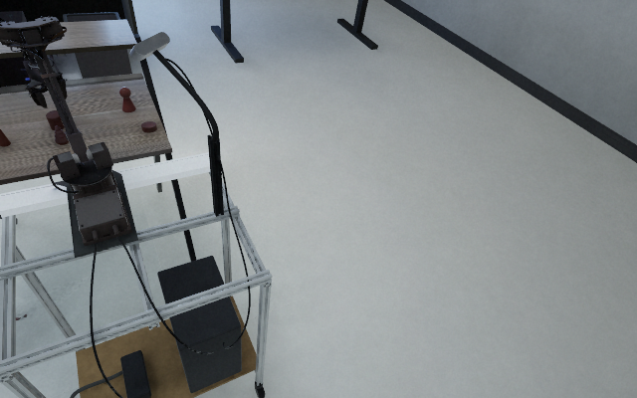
Guess how far the surface at (72, 225) is from the lens.
Options: 0.30 metres | 0.86 metres | 0.51 metres
Answer:
0.86 metres
Guess how far the surface at (203, 371) is from the lens.
Options: 8.27 metres | 4.19 metres | 1.07 metres | 2.12 metres
Answer:
1.07 metres
Guess how far the surface at (49, 265) is from the lens.
Options: 0.08 metres | 0.80 metres | 0.17 metres | 0.36 metres
Answer:
0.80 metres
Guess how far the surface at (249, 287) is from the lens.
Options: 1.37 metres | 0.82 metres | 2.28 metres | 3.80 metres
Answer:
0.82 metres
Guess how far the surface at (256, 380) is from the lens.
Options: 0.86 metres | 1.27 metres
Answer:
1.27 metres
Guess how far the surface at (34, 53) is from the lens.
Options: 1.41 metres | 0.71 metres
Answer:
0.71 metres
Any idea how far the surface at (203, 371) is from the surface at (49, 265)?
Options: 1.09 metres | 2.38 metres | 5.19 metres | 0.50 metres
Answer:
0.50 metres
How far does the surface at (33, 40) lie from the point of view of this shot?
Options: 0.39 metres | 0.69 metres
Answer:
0.69 metres
